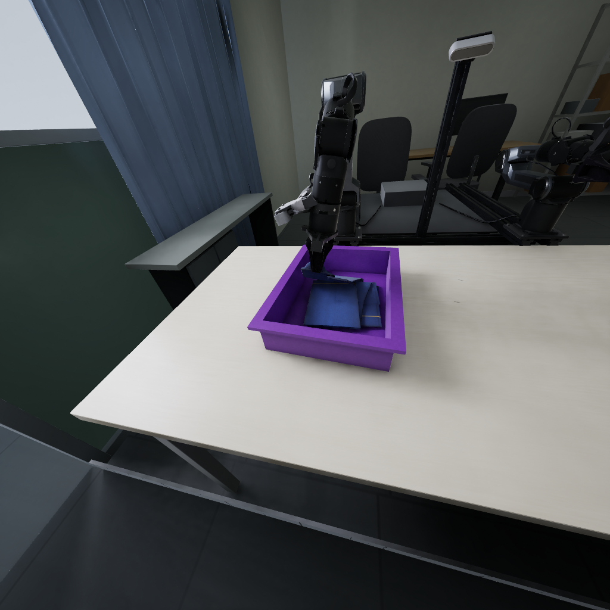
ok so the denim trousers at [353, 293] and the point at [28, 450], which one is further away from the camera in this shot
I think the point at [28, 450].
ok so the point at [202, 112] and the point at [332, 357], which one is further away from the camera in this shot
I think the point at [202, 112].
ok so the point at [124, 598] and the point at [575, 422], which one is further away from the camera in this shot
I think the point at [124, 598].
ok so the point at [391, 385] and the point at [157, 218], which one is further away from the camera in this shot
I think the point at [157, 218].
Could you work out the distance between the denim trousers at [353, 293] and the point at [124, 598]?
That's roughly 120.0 centimetres.
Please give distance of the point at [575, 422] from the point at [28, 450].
They're about 199.5 centimetres apart.
